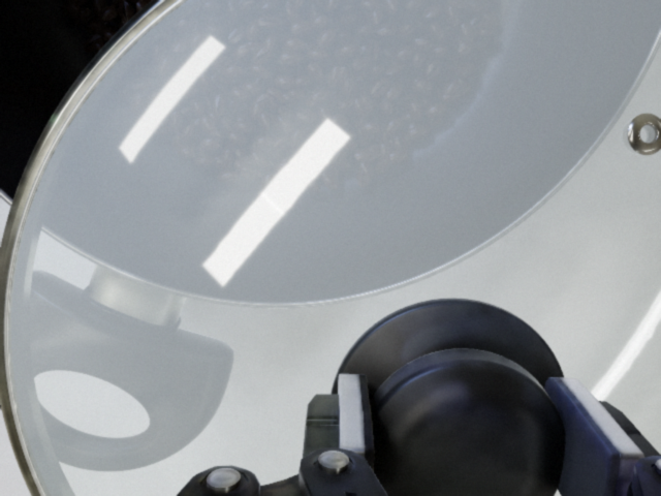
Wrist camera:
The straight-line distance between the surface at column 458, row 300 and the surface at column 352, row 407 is 3.9 cm.
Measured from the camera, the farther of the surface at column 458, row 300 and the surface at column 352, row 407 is the surface at column 458, row 300.
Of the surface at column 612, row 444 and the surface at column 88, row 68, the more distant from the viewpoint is the surface at column 88, row 68.
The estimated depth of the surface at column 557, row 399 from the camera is 15.1 cm.
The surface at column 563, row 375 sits 16.3 cm from the camera.
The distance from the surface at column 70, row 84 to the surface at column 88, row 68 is 13.6 cm.
